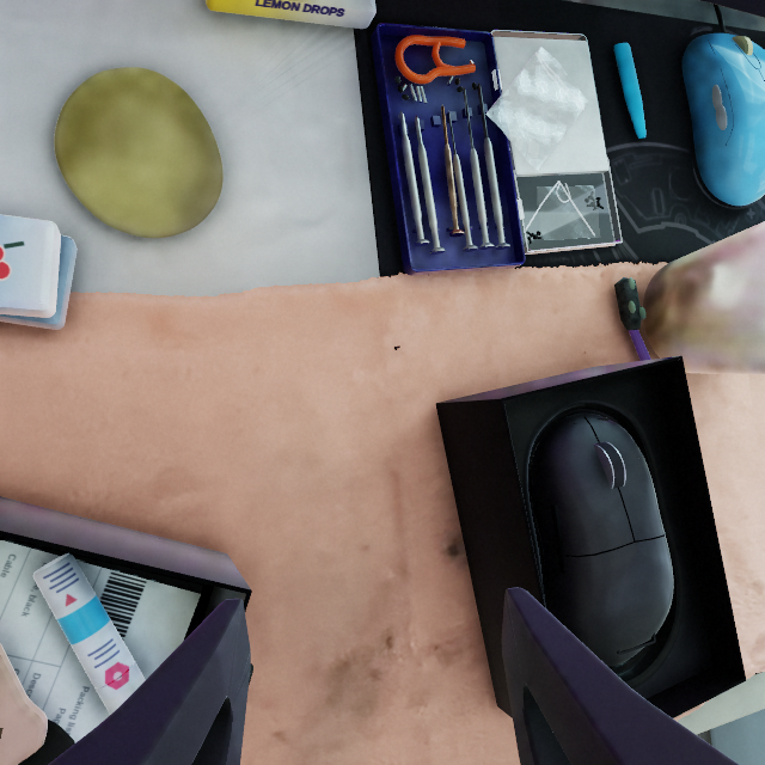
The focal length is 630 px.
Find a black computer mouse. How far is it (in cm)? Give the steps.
Location: (582, 527)
Endpoints: (588, 413), (620, 664)
Size in the image = sqrt((620 - 588)^2 + (664 - 413)^2) = 253 px
True size ≈ 12.2 cm
Depth = focal length * true size / size in the image = 630 * 12.2 / 253 = 30.4 cm
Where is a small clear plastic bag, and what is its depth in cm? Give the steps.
Location: (525, 108)
Endpoints: (510, 84), (567, 131)
Size in the image = sqrt((567 - 510)^2 + (131 - 84)^2) = 74 px
True size ≈ 4.5 cm
Depth = focal length * true size / size in the image = 630 * 4.5 / 74 = 38.3 cm
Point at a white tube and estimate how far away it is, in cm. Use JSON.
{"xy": [63, 600], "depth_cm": 23.8}
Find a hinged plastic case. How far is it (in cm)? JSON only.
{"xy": [560, 221], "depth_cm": 37.2}
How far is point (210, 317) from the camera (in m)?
0.303
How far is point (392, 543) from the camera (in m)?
0.329
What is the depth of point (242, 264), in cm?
31.2
